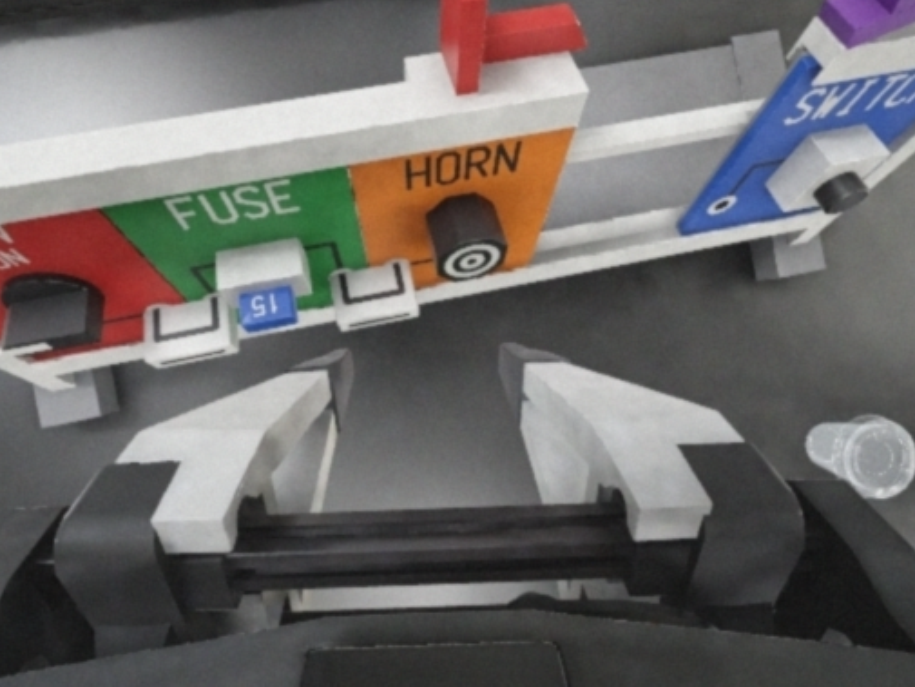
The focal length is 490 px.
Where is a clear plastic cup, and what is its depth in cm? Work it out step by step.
Position in the image: (818, 441)
Endpoints: (818, 465), (828, 422)
Size in the image = √((828 - 818)² + (465 - 422)²) = 44 px
True size ≈ 2.7 cm
Depth = focal length · true size / size in the image = 490 · 2.7 / 44 = 30.1 cm
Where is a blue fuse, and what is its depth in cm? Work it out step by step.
Position in the image: (270, 299)
Endpoints: (239, 314), (296, 303)
Size in the image = √((296 - 239)² + (314 - 303)²) = 58 px
True size ≈ 2.1 cm
Depth = focal length · true size / size in the image = 490 · 2.1 / 58 = 17.7 cm
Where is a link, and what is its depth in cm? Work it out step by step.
Position in the image: (377, 283)
Endpoints: (333, 303), (414, 287)
Size in the image = √((414 - 333)² + (303 - 287)²) = 83 px
True size ≈ 3.6 cm
Depth = focal length · true size / size in the image = 490 · 3.6 / 83 = 21.3 cm
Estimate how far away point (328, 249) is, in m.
0.20
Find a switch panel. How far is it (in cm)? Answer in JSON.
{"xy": [828, 158], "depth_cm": 19.4}
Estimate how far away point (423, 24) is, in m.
0.29
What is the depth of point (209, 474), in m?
0.08
